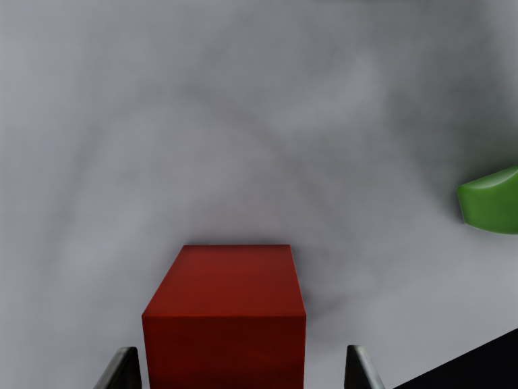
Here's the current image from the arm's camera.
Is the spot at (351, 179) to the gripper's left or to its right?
right
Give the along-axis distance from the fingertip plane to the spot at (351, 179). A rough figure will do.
around 1in
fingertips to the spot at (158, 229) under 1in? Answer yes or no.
no
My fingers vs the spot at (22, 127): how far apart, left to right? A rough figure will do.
left by 4in
